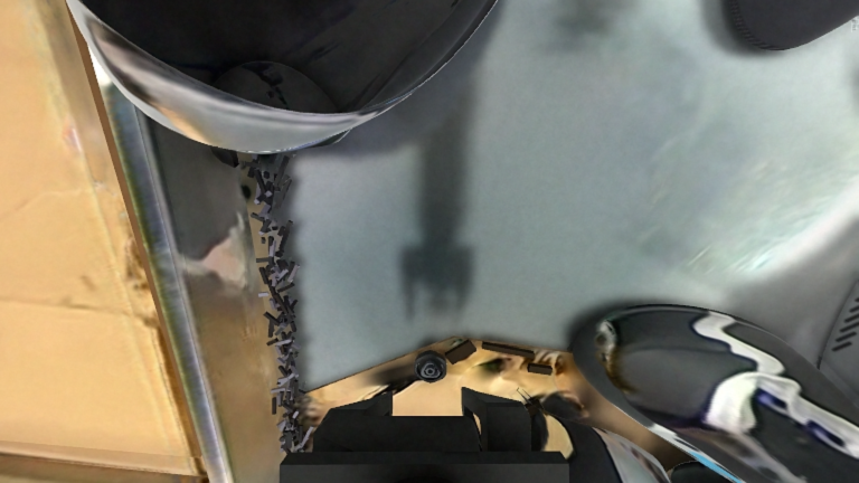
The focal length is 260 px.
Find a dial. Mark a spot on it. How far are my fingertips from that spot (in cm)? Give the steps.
Where the fingertips would meet: at (427, 399), depth ≈ 19.1 cm
Dial: at (435, 366), depth ≈ 22.6 cm
Ahead = object depth - fingertip depth = 22.6 - 19.1 = 3.5 cm
Right of the fingertips ≈ 0.7 cm
Down from the fingertips ≈ -0.7 cm
Straight-line distance = √(ahead² + right² + down²) = √(3.5² + 0.7² + (-0.7)²) = 3.6 cm
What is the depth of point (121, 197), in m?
0.20
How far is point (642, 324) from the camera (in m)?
0.20
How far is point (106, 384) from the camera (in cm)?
25.1
